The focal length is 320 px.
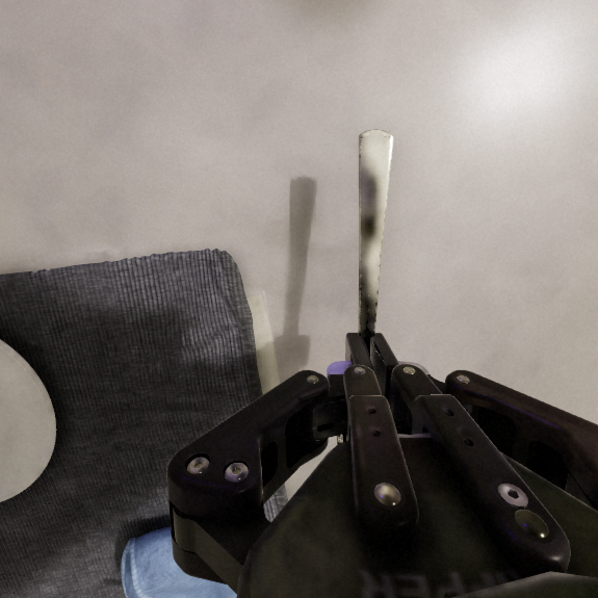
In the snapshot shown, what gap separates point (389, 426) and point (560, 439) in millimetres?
51

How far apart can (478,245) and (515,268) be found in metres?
0.031

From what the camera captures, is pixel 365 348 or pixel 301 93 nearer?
pixel 365 348

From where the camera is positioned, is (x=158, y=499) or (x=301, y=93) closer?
(x=301, y=93)

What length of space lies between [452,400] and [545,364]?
187 mm

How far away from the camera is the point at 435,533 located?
0.226ft

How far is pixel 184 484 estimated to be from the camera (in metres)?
0.080

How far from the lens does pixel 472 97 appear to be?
173mm

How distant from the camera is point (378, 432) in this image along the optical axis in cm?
8.7

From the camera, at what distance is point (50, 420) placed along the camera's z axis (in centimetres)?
22.5

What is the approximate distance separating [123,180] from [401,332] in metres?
0.204

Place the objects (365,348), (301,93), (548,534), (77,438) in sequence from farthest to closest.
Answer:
(77,438) > (301,93) > (365,348) > (548,534)

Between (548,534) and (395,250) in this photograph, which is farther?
(395,250)

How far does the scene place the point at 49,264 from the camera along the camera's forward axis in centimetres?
21.0

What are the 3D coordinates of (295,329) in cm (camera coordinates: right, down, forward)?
(-0.1, 1.8, 22.2)

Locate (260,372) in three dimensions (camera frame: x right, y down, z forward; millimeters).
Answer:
(-25, 48, 233)

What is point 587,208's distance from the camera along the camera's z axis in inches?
7.59

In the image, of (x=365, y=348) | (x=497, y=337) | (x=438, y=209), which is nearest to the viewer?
(x=365, y=348)

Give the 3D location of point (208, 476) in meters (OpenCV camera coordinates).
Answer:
(-0.020, 0.040, 0.081)

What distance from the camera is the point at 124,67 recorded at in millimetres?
172

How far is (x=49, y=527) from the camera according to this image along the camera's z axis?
0.272 metres

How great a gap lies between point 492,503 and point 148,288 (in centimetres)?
20.4

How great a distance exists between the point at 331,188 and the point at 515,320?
6.22 inches
